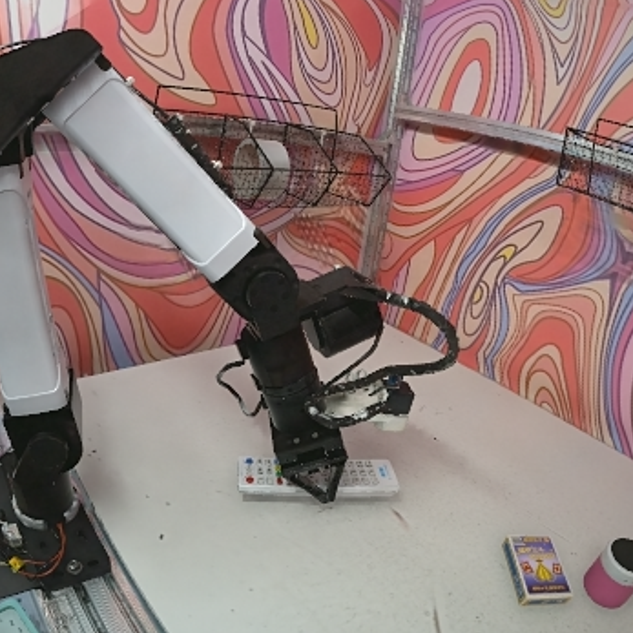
* **viewer distance to the colourful card pack at [540, 553]:** 433 millimeters
* **viewer distance to the white remote control at [367, 480]:** 498 millimeters
* **viewer distance to the surface at [24, 581]:** 320 millimeters
* **viewer distance to the surface at [542, 529]:** 492 millimeters
* **viewer distance to the surface at [128, 188]:** 304 millimeters
* **viewer distance to the surface at [48, 453]:** 338 millimeters
* **depth reading for the surface at [518, 440]:** 670 millimeters
* **distance from camera to the surface at [247, 349]:** 417 millimeters
